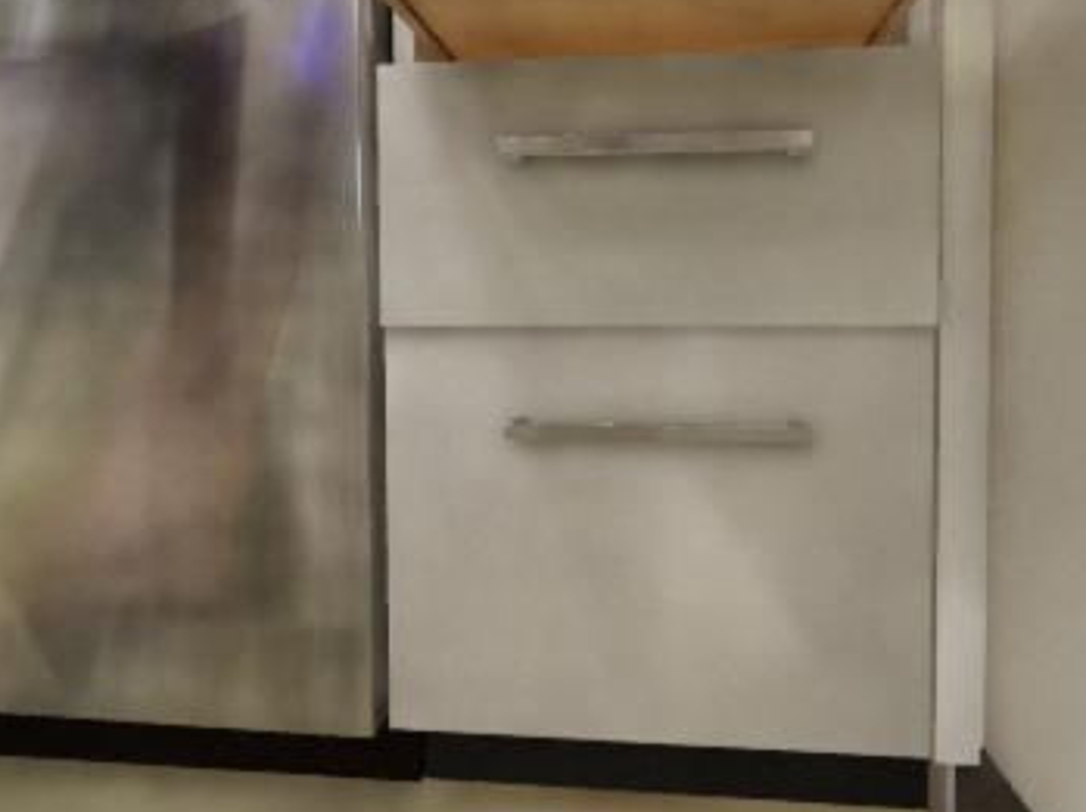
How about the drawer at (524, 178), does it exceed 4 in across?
yes

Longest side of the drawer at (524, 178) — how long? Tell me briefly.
close to 17.5 in

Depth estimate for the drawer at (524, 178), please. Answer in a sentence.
It's 21.2 in away.

